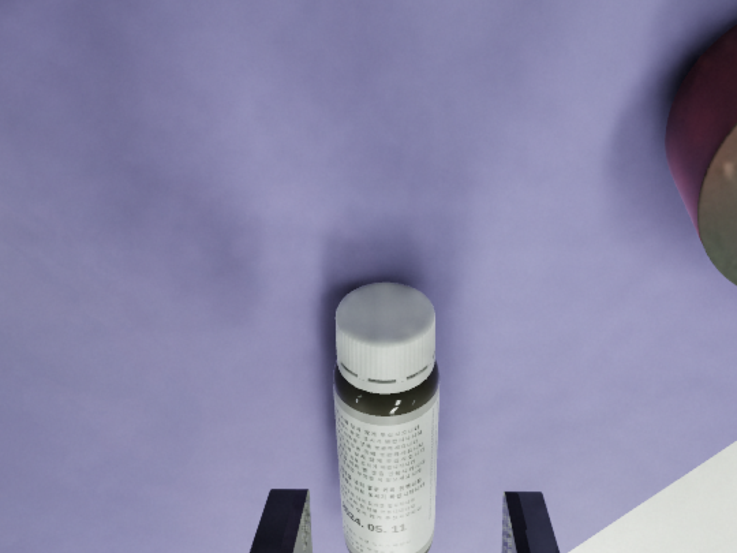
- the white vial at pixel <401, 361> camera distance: 17.6 centimeters
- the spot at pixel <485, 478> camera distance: 23.3 centimeters
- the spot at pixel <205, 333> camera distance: 20.3 centimeters
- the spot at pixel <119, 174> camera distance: 17.7 centimeters
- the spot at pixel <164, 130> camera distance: 17.1 centimeters
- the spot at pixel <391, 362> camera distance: 17.6 centimeters
